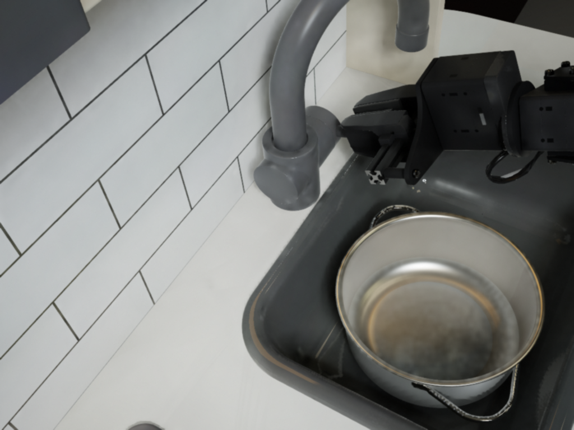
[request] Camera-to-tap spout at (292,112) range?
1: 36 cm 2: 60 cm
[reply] 1
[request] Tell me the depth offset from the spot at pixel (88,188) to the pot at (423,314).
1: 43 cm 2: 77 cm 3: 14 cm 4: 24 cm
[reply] 3
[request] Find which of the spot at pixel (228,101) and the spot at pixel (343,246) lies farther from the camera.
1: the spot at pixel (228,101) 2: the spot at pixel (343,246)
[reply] 2
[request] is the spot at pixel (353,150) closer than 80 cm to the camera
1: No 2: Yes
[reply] 2
